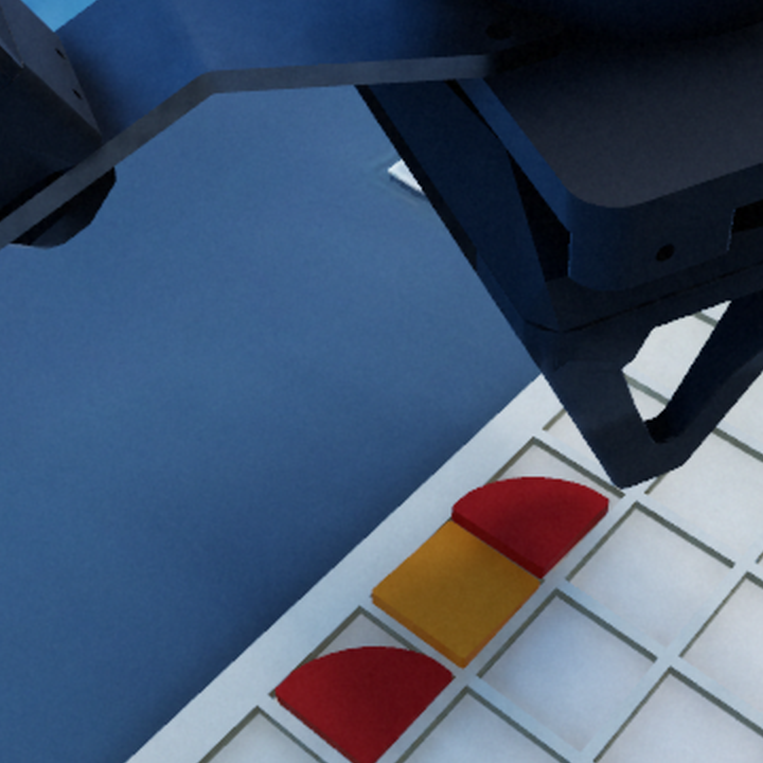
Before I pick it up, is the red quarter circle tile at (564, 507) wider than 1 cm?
Yes.
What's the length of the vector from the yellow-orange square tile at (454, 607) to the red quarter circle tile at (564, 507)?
About 3.4 cm.
